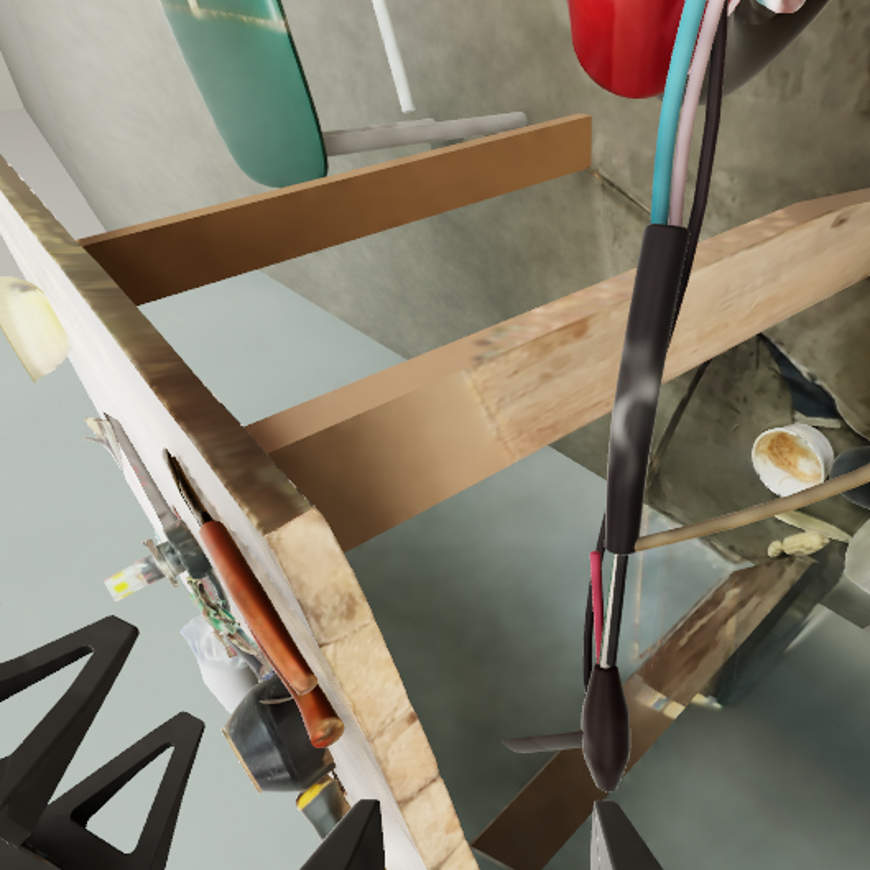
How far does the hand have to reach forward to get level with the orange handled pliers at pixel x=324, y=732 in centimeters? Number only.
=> 15.7
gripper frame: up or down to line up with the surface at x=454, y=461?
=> down
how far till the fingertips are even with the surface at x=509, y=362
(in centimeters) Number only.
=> 34.1
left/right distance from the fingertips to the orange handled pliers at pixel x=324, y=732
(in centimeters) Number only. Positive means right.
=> -7.7
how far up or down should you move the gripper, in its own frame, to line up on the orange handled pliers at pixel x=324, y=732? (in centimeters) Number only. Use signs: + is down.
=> 12.0
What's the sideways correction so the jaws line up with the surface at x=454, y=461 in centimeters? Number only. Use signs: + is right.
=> -3.3
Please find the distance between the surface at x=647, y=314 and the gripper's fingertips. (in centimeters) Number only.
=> 8.2
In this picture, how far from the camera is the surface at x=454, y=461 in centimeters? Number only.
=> 42.3
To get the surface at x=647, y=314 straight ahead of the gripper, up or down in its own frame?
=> up
